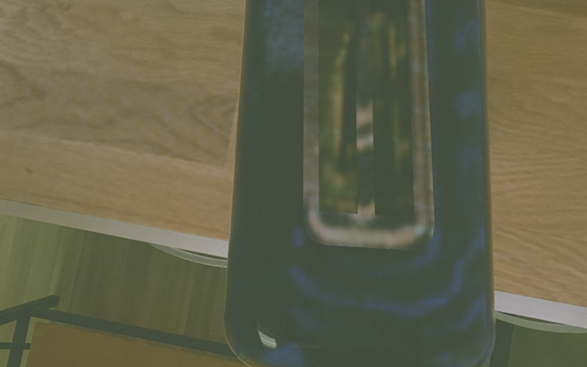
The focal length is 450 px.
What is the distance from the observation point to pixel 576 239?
312mm

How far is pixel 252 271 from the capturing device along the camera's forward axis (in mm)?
147

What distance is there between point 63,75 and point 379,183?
28.3 centimetres

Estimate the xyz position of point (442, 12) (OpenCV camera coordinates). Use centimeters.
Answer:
(5.3, -6.0, 15.9)

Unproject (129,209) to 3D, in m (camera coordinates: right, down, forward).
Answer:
(-0.118, 0.018, 0.325)

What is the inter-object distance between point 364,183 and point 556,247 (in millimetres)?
231

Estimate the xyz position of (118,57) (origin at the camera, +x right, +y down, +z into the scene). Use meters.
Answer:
(-0.129, -0.093, 0.334)

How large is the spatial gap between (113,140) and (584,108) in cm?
33.7

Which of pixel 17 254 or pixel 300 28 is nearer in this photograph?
pixel 300 28

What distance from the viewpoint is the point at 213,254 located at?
1.143 feet

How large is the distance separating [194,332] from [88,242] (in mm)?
387

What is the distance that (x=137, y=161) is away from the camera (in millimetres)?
327

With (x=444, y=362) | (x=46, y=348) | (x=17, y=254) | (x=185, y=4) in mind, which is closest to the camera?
(x=444, y=362)

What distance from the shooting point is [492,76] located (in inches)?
12.68

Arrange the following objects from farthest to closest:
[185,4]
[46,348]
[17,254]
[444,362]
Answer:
[17,254] → [46,348] → [185,4] → [444,362]

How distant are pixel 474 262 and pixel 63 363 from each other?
118.8 centimetres

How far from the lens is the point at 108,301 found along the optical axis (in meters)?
1.246

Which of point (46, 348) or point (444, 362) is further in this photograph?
point (46, 348)

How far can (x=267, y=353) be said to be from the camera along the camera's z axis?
0.470 ft

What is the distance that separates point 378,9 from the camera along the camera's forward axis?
0.522 feet

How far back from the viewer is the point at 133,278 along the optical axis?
1.248 m

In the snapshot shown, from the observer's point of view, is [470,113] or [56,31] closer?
[470,113]

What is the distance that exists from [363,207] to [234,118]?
199mm
